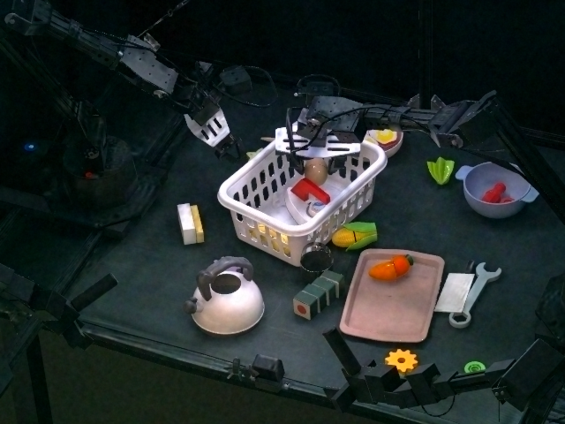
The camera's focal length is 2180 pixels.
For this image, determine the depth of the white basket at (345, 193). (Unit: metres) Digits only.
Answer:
3.79
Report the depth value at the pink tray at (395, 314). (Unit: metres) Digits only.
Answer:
3.71
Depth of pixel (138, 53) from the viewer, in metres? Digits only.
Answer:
3.77
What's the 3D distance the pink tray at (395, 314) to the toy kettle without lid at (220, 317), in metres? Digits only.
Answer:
0.30
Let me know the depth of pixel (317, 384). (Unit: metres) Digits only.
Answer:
3.60
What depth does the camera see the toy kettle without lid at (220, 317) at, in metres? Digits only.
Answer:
3.66
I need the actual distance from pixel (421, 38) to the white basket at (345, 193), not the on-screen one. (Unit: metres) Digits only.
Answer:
0.38
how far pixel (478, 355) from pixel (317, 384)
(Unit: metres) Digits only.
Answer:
0.27
